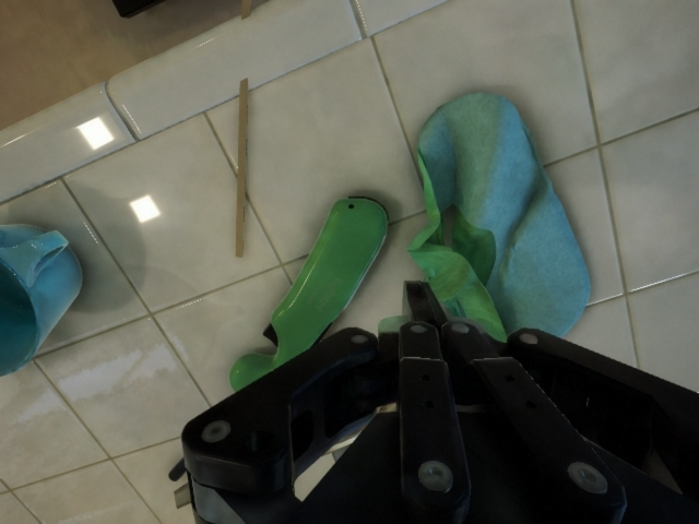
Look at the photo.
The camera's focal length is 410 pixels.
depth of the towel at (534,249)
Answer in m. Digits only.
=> 0.267
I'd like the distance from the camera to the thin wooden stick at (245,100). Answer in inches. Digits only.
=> 10.0
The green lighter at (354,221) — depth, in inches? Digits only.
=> 10.2
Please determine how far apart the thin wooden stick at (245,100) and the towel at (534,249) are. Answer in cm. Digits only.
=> 20.8
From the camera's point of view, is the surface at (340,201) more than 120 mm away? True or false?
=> True.
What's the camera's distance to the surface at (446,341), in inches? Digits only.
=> 4.7
